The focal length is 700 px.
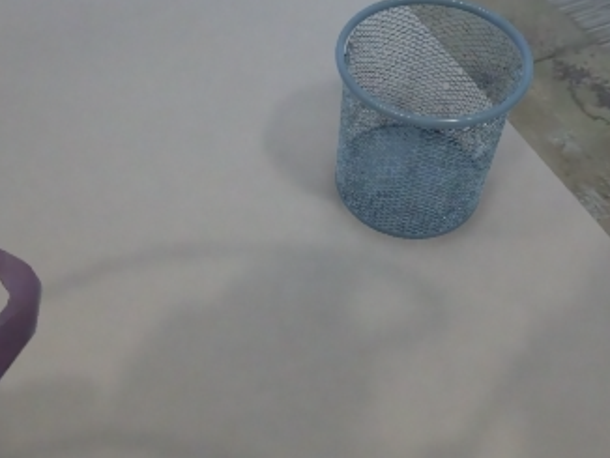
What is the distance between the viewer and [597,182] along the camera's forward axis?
1.752m

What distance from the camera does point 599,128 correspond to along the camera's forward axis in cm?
185.1

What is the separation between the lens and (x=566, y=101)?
1.902m

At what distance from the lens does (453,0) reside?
13.59 inches

